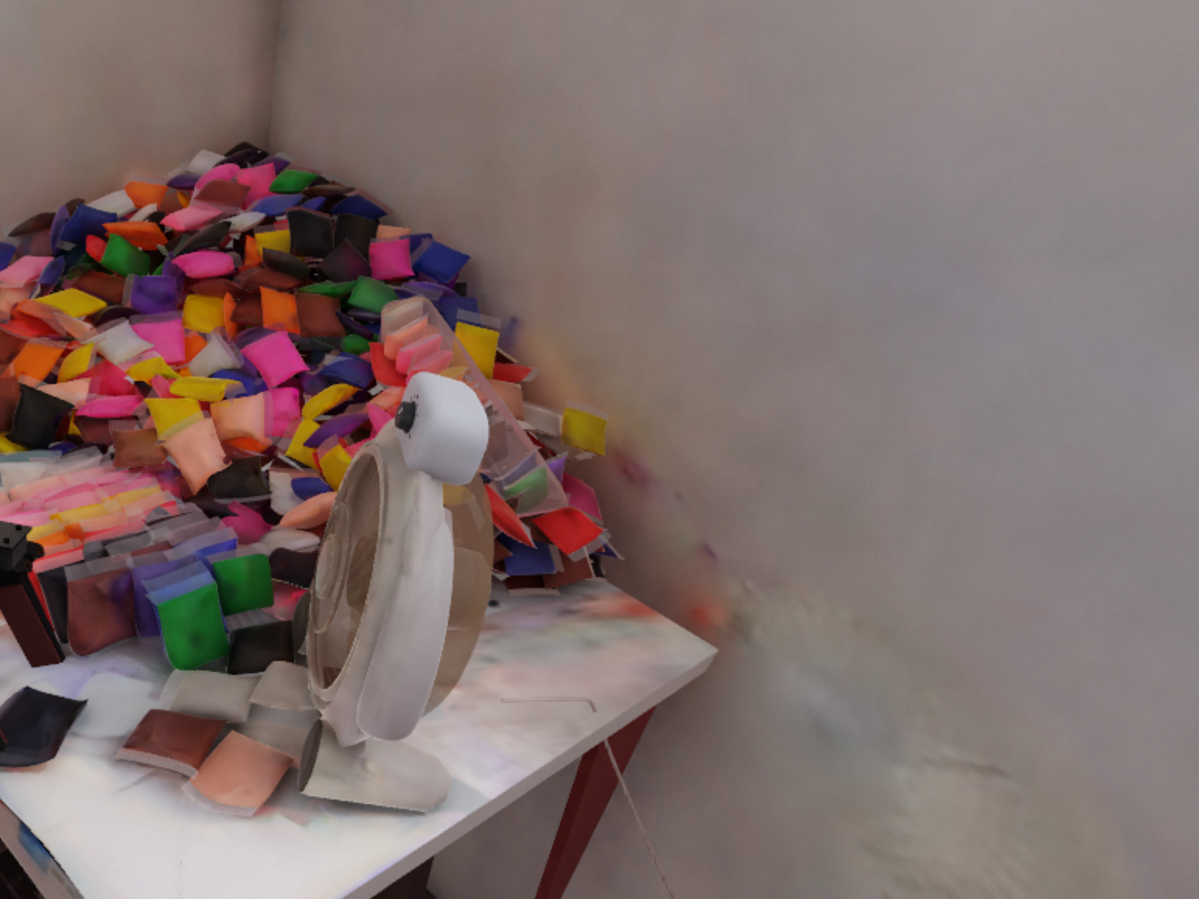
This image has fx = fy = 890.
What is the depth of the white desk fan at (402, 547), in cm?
62.0
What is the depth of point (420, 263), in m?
1.082
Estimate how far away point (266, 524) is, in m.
0.872
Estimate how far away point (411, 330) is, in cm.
92.9
